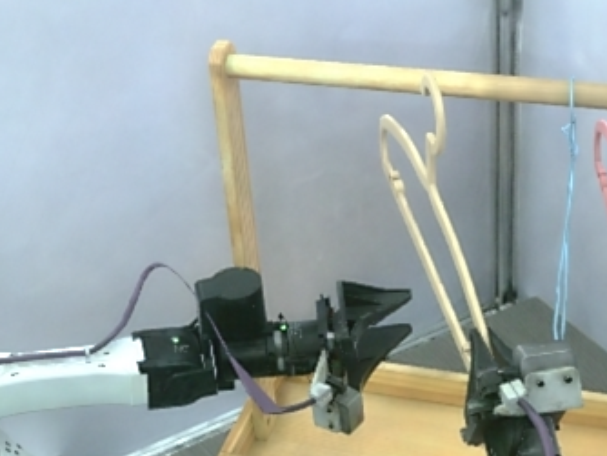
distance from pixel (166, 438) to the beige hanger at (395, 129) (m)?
0.75 meters.
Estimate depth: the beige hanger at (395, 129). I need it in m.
1.48 meters.
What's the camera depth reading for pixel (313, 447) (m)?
1.96 meters.
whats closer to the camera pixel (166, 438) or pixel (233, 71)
Pixel (233, 71).
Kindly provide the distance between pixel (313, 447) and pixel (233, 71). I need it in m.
0.57 meters.
